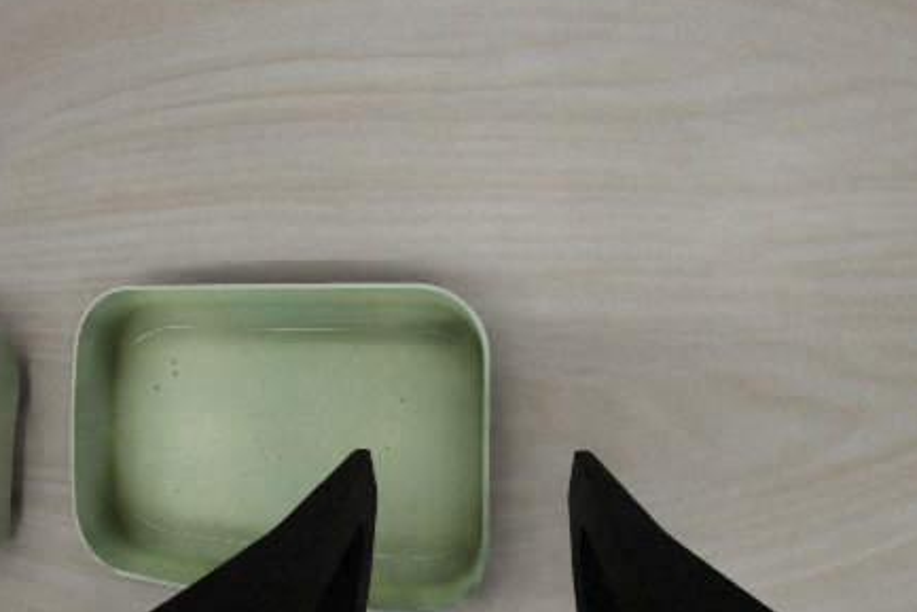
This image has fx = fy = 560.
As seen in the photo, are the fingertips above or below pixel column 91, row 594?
above
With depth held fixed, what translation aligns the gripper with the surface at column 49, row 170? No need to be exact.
17 centimeters to the left and 4 centimeters up
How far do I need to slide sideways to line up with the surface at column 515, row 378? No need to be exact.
1 centimeter to the right
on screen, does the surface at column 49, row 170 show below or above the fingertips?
above
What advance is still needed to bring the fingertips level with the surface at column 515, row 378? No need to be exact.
5 centimeters
